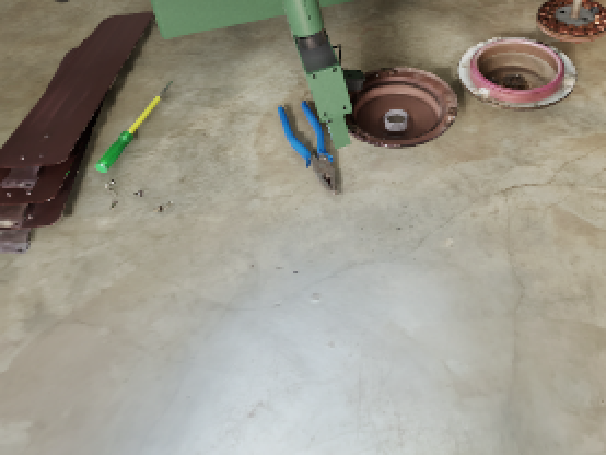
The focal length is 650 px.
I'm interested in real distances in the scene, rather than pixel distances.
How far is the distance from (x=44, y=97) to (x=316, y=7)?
589 mm

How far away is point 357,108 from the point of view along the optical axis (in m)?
1.051

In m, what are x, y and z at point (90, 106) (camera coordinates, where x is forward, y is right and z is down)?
(1.098, -0.351, -0.206)

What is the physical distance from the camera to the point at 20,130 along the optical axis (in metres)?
1.084

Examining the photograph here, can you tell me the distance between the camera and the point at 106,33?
1.282m

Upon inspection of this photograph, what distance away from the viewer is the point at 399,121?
3.390 ft

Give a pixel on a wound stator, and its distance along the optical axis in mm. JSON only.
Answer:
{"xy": [589, 25], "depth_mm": 1097}

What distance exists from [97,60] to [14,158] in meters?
0.279

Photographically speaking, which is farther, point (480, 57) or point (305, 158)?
point (480, 57)

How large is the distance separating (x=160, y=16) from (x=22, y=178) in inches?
13.78

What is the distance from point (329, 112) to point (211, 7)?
16.83 inches

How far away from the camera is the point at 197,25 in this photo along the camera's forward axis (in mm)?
1132

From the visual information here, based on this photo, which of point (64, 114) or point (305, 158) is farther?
point (64, 114)

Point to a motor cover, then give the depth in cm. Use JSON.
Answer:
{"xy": [504, 60], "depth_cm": 110.0}

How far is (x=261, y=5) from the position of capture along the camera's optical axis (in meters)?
1.130

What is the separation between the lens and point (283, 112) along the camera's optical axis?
105.8 cm

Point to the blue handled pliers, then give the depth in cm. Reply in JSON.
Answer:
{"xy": [324, 171], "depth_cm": 96.6}

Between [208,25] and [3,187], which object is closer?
[3,187]

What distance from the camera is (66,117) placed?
1091 mm

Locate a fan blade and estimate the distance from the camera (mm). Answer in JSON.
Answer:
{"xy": [79, 95], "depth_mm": 1134}

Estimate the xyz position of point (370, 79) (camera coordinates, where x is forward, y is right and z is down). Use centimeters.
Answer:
(106.2, 11.3, -24.8)
